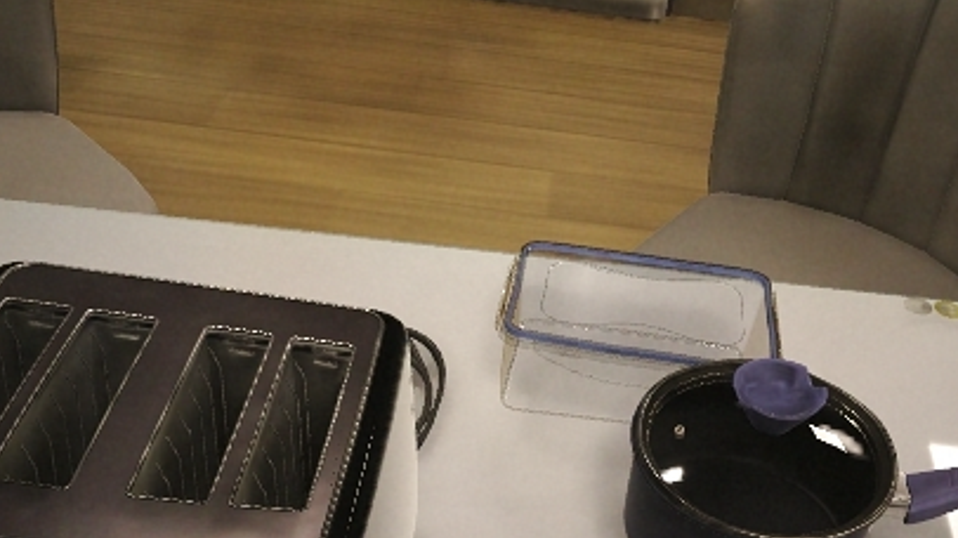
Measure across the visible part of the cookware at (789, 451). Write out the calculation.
Real size ~ 16.3 cm
Opposite edges: (640, 451), (896, 451)
Apparent size = 896 - 640 = 256 px
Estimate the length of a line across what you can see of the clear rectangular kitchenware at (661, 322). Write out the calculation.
Real size ~ 20.4 cm
Opposite edges: (500, 301), (780, 339)
Apparent size = sqrt((780 - 500)**2 + (339 - 301)**2) = 283 px
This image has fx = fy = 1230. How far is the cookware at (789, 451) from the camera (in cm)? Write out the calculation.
Depth = focal length * real size / apparent size = 1230 * 16.3 / 256 = 78.3 cm
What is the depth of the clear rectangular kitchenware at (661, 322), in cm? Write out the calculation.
Depth = focal length * real size / apparent size = 1230 * 20.4 / 283 = 88.7 cm
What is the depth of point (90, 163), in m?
1.618
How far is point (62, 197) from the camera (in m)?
1.538
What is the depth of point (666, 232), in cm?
166.5
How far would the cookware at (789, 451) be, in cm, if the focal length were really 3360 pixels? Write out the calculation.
Depth = focal length * real size / apparent size = 3360 * 16.3 / 256 = 213.9 cm
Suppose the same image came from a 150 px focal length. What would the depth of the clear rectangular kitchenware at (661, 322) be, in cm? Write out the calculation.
Depth = focal length * real size / apparent size = 150 * 20.4 / 283 = 10.8 cm
